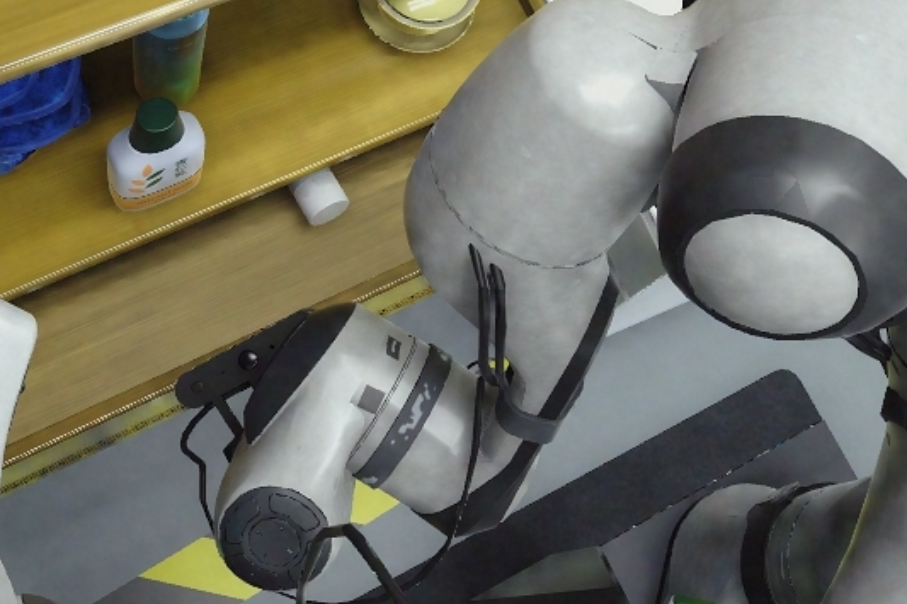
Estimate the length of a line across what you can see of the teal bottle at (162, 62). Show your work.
Real span ≈ 5.4 cm
Edges: (132, 62), (200, 62)
Span in the image = 200 − 132 = 68 px
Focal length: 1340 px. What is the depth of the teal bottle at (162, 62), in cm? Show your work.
Distance = focal length × real span / span in the image = 1340 × 5.4 / 68 = 106.4 cm
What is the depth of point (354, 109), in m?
1.153
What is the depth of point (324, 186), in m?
1.220
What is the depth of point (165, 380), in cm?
105.5
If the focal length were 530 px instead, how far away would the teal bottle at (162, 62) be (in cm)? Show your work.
Distance = focal length × real span / span in the image = 530 × 5.4 / 68 = 42.1 cm
